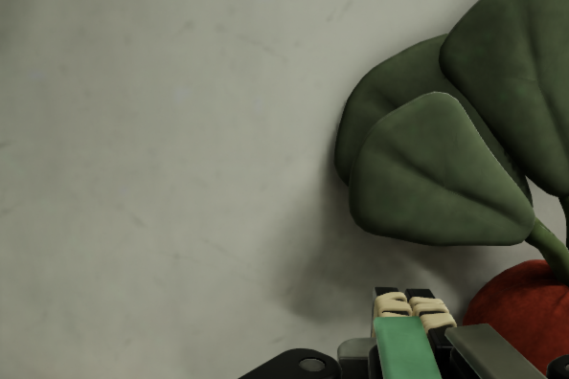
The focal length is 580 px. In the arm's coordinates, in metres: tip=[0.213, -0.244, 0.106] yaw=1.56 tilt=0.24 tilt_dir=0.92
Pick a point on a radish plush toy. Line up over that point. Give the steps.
Radish plush toy: pixel (509, 89)
Spot straight below the gripper: (336, 222)
Error right in the picture ≈ 0.055 m
Error up in the picture ≈ 0.058 m
Picture right, in the arm's axes = (cos(yaw), sin(yaw)) = (cos(1.56), sin(1.56)) = (0.011, 1.000)
Picture up, in the arm's axes = (-sin(yaw), cos(yaw)) = (-1.000, 0.011)
Move = error right · picture right + error up · picture up = 0.055 · (0.011, 1.000) + 0.058 · (-1.000, 0.011) = (-0.057, 0.056) m
Target = tip + move = (0.213, -0.244) + (-0.057, 0.056) = (0.156, -0.188) m
Distance to move = √((-0.057)² + 0.056²) = 0.080 m
Lined up to begin with (within 0.02 m)? 0.080 ≥ 0.02, so no
